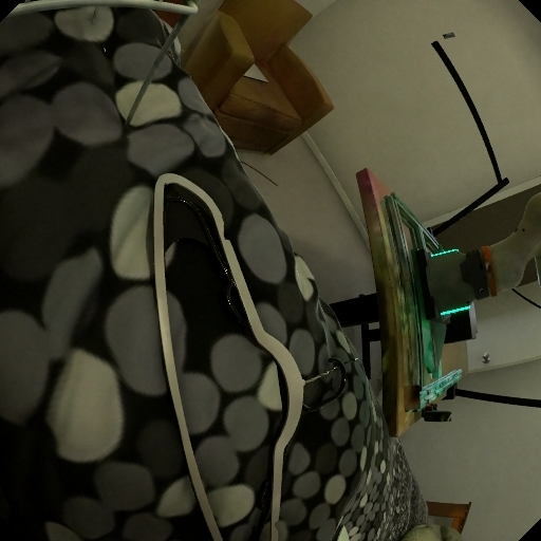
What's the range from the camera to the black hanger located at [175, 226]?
21.4 centimeters
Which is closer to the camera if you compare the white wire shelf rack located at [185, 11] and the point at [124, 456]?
the white wire shelf rack located at [185, 11]
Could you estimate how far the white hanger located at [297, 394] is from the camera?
24.5 centimeters
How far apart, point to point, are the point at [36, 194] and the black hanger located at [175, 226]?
13.2 centimeters
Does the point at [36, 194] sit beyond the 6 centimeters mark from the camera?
yep
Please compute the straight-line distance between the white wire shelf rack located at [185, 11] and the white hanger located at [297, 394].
34.5 centimeters
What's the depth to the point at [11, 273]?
11.8 centimeters
